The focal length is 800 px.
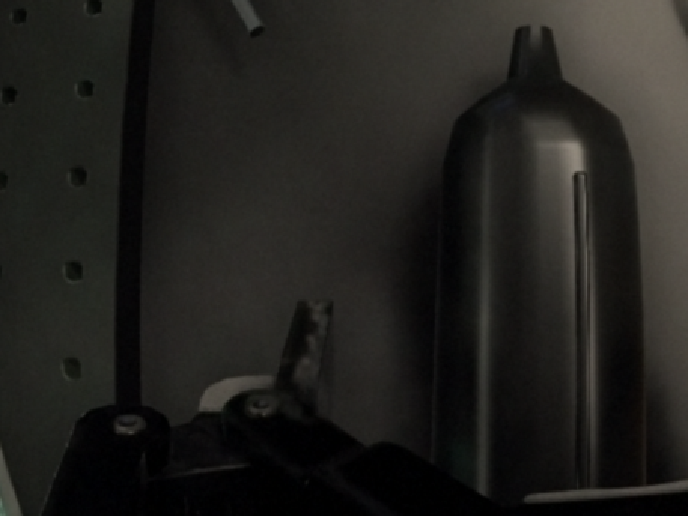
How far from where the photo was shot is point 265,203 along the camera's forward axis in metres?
0.215

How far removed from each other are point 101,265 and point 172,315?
24 millimetres

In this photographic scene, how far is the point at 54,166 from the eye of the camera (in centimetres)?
20.8

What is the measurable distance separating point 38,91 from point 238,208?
6.7 cm

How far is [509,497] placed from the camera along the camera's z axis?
15.1cm

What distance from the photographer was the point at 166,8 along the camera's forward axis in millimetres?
229

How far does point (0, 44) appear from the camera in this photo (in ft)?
0.711

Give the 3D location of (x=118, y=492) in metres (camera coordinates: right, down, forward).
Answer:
(-0.028, 0.029, 0.094)

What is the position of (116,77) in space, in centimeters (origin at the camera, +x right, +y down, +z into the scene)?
(-6.3, -4.8, 20.9)

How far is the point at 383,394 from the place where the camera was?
7.98 inches

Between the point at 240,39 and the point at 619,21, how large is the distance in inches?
4.32

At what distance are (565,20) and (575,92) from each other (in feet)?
0.169

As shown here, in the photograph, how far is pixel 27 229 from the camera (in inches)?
8.10

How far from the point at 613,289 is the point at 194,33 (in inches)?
5.55

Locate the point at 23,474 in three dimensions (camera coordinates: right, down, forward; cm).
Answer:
(-8.5, 5.9, 19.6)

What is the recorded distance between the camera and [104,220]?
20.3 cm

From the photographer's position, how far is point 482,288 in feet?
0.524
